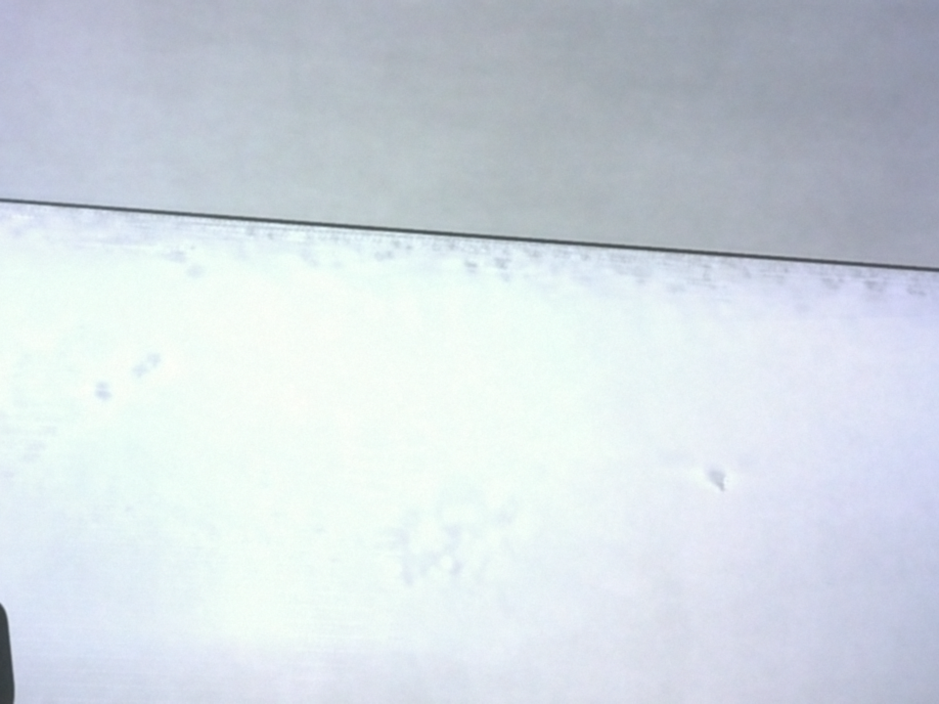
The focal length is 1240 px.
(1) Sideways move to line up with the point at (71, 339), please. Roughly is fine.
Solution: left 12 centimeters
(2) Sideways move to line up with the point at (671, 360), please. Roughly is fine.
Solution: right 7 centimeters
(3) Sideways move to line up with the point at (168, 350), please. Roughly is fine.
Solution: left 9 centimeters
(4) Camera distance of the point at (671, 360)? Roughly is fine.
Solution: 40 centimeters
(5) If the gripper moves 50 centimeters in the direction it points, is it still short of the point at (168, 350), or not?
Solution: no
(6) What's the depth to the point at (71, 339)? Roughly is fine.
Solution: 38 centimeters
